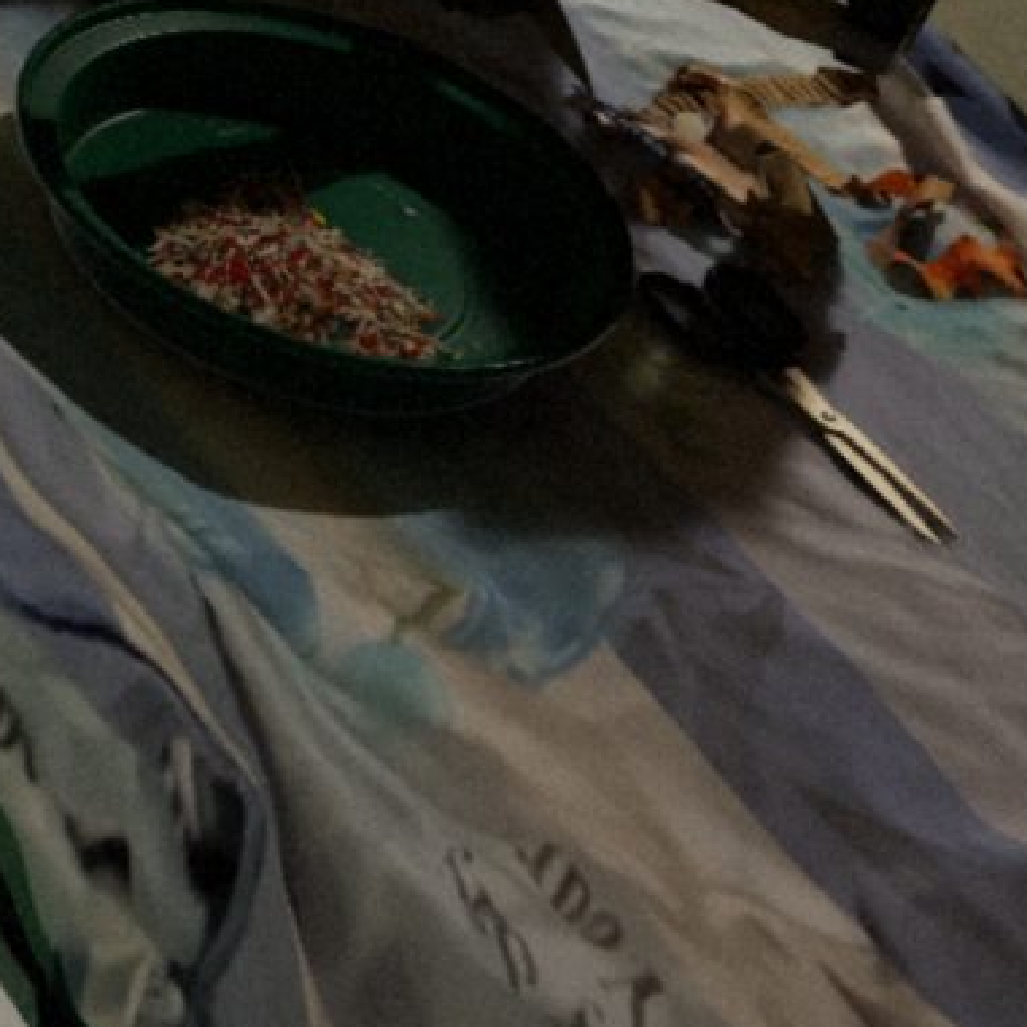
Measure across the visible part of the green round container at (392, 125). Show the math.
True size ≈ 35.4 cm
Opposite edges: (13, 106), (623, 309)
Apparent size = sqrt((623 - 13)^2 + (309 - 106)^2) = 643 px
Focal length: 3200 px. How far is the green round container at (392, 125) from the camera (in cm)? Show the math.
Distance from the camera = focal length * true size / apparent size = 3200 * 35.4 / 643 = 176.2 cm
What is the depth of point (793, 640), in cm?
163.4
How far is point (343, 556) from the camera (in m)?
1.595
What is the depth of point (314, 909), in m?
1.379
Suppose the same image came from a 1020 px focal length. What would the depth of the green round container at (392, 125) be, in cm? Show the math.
Distance from the camera = focal length * true size / apparent size = 1020 * 35.4 / 643 = 56.2 cm
